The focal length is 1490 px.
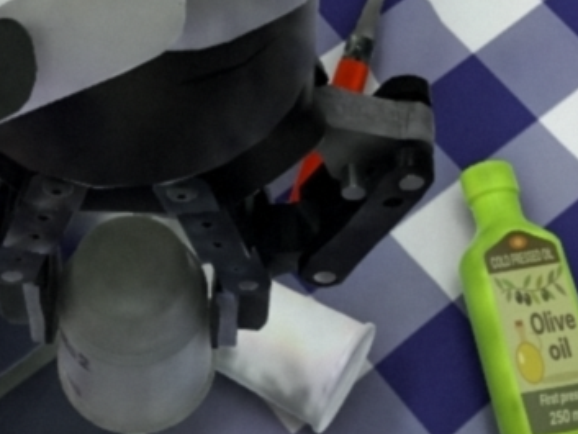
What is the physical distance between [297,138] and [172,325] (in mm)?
85

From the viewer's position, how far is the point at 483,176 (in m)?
0.598

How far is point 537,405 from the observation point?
1.819 ft

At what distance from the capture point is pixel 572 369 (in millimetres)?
561

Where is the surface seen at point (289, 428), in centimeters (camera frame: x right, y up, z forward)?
(0.0, -8.2, 57.7)

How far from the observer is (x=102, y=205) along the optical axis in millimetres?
335

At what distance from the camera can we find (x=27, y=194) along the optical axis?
0.316m

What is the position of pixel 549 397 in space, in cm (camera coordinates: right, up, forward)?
(9.8, -6.8, 55.6)

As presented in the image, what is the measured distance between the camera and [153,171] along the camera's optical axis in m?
0.275

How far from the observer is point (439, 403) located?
58.4cm

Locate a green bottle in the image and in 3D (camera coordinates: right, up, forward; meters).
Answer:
(531,343), at (0.093, -0.048, 0.565)

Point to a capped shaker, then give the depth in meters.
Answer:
(112, 326), 0.372 meters

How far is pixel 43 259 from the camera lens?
35.6 centimetres
